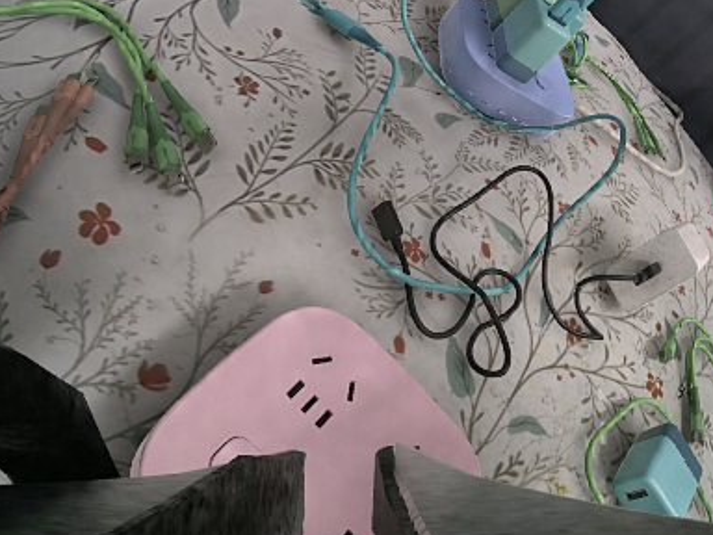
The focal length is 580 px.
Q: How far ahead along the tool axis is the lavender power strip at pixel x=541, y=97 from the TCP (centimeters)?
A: 29.1
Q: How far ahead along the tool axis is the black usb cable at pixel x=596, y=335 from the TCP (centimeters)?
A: 22.7
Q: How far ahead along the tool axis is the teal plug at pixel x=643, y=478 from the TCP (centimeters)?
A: 15.6
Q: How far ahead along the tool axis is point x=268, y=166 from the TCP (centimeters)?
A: 18.2
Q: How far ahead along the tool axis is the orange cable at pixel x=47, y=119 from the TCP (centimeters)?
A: 12.1
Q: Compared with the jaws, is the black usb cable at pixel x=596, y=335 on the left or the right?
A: right
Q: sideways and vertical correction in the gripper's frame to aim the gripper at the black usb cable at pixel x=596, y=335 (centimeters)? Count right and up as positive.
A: (12.7, -4.1)
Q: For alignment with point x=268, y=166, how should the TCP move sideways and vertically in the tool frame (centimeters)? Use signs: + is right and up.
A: (-4.5, 5.1)
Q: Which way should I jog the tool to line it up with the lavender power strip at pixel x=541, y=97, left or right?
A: right
